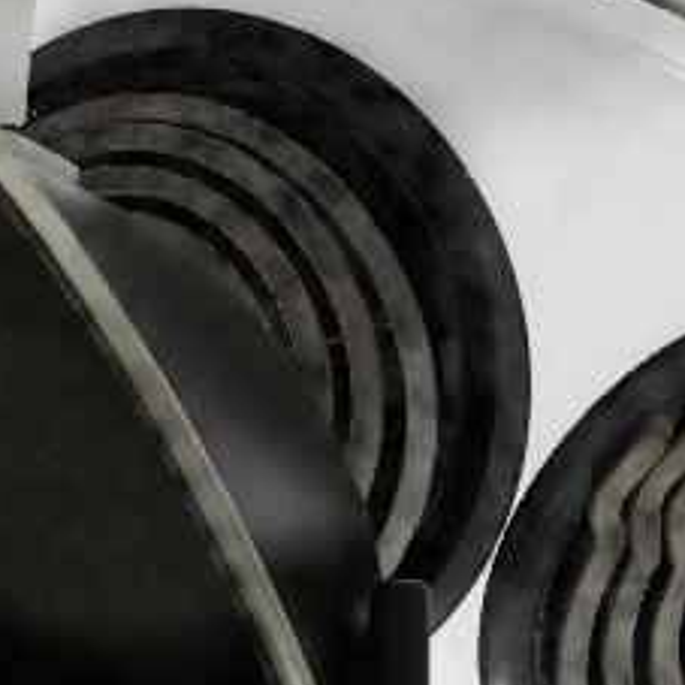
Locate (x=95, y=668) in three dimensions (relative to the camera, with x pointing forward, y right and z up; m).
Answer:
(0.110, -0.047, -0.064)

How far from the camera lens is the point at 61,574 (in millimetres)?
111

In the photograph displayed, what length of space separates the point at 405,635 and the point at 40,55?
0.209 metres

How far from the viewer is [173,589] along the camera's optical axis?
0.107m

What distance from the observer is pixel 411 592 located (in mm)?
69

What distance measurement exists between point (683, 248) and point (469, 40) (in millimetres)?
87

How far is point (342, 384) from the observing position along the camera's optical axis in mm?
215

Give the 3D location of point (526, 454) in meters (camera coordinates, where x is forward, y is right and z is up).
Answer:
(0.169, 0.048, -0.031)

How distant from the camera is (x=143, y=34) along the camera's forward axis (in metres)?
0.185

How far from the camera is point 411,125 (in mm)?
170

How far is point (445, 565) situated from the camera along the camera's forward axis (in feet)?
0.553

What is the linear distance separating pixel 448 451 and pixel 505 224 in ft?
0.212

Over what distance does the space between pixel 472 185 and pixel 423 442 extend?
0.069 m

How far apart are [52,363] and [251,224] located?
0.073 m

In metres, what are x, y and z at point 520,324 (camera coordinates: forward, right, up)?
(0.166, 0.046, 0.004)

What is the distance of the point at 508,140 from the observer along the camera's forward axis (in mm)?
170

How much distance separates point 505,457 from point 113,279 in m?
0.133

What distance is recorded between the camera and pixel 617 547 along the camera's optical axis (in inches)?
6.00
